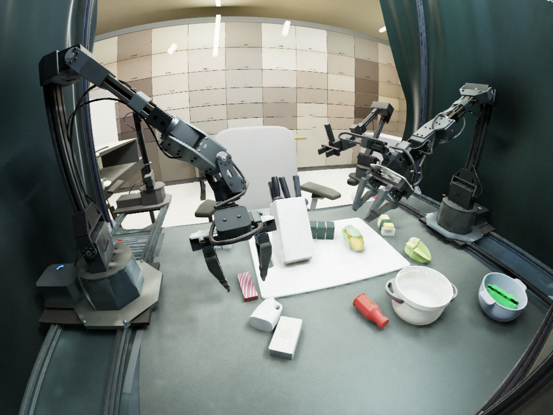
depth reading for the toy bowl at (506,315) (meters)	0.261
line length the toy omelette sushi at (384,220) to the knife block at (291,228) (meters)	0.312
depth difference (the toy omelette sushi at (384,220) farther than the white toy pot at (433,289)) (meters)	0.257
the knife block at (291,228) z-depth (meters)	0.509
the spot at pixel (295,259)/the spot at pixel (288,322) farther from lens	spot at pixel (295,259)
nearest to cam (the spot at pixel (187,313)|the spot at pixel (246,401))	spot at pixel (246,401)
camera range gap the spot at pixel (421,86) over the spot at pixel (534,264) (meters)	0.361
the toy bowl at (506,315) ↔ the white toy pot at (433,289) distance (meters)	0.173
